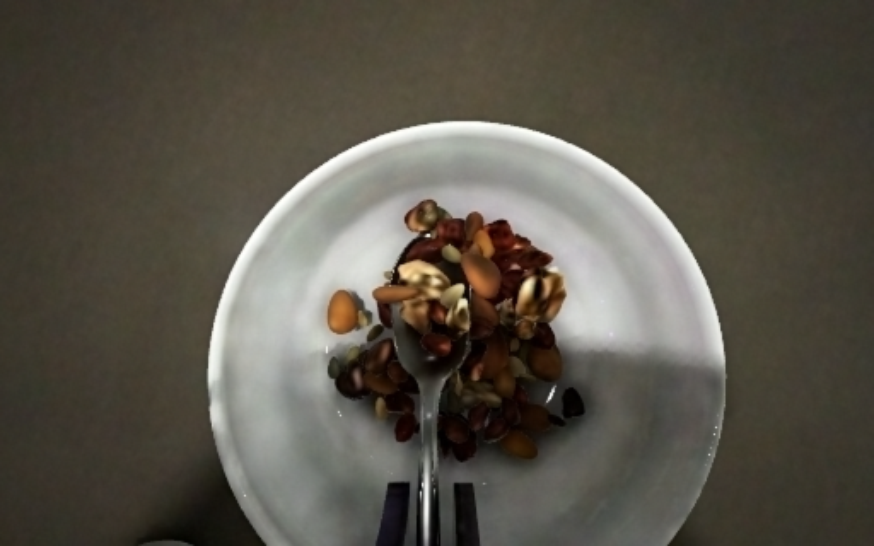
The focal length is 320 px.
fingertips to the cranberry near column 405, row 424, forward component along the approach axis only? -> 32 millimeters.
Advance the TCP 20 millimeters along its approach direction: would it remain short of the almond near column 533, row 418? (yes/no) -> Yes.
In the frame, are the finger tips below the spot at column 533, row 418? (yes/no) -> Yes.
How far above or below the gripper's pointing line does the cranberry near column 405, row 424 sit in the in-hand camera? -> 8 millimeters up.
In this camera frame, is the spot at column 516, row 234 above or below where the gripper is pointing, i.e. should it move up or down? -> Up.
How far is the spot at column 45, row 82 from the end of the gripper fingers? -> 306 millimeters.
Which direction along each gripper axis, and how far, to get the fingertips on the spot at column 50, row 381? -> 207 millimeters left; 8 millimeters up; 67 millimeters forward.
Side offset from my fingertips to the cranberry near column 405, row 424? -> 11 millimeters left.
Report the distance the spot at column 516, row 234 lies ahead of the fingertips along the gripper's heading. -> 57 millimeters.
